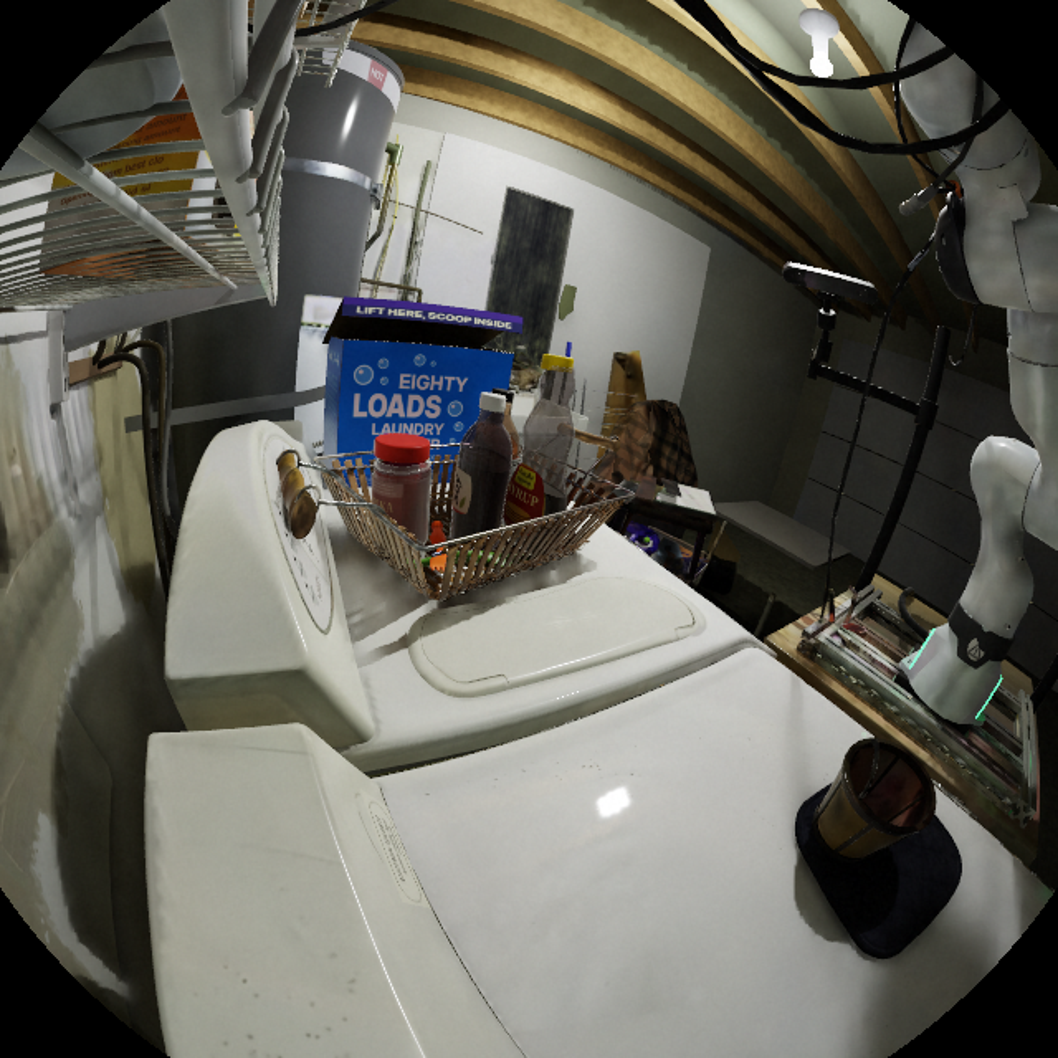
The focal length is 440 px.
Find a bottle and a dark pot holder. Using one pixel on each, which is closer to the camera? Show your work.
Bottle: at (478, 488), depth ≈ 50.4 cm
Dark pot holder: at (855, 893), depth ≈ 16.4 cm
Compare the depths: 16.4 < 50.4
Closer: dark pot holder
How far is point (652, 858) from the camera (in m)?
0.21
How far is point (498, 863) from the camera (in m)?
0.20
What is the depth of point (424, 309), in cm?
59.8
